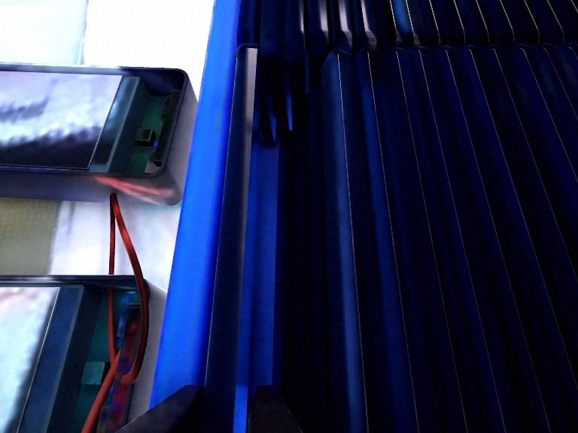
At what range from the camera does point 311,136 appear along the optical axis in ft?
0.41

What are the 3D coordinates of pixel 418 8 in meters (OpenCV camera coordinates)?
(0.049, -0.080, 0.126)

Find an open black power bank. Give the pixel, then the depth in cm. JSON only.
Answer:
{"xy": [69, 137], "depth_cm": 15.6}

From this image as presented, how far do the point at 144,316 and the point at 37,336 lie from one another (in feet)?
0.15

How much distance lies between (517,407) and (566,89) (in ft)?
0.32

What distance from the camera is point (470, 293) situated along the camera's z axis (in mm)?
79

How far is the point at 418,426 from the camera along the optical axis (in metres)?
0.07

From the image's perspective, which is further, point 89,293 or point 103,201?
point 103,201

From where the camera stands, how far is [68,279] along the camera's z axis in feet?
0.41

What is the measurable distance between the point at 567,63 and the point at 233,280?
12.9 cm

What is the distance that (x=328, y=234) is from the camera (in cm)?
9.7

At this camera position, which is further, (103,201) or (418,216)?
(103,201)

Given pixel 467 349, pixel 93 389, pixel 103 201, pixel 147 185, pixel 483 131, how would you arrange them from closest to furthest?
pixel 467 349 → pixel 483 131 → pixel 93 389 → pixel 147 185 → pixel 103 201

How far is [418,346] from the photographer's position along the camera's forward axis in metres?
0.07

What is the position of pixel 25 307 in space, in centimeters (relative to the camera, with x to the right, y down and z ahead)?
(-9.9, 3.5, 12.4)

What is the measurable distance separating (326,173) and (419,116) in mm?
33

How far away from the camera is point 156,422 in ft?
0.18

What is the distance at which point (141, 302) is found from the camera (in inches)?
4.42
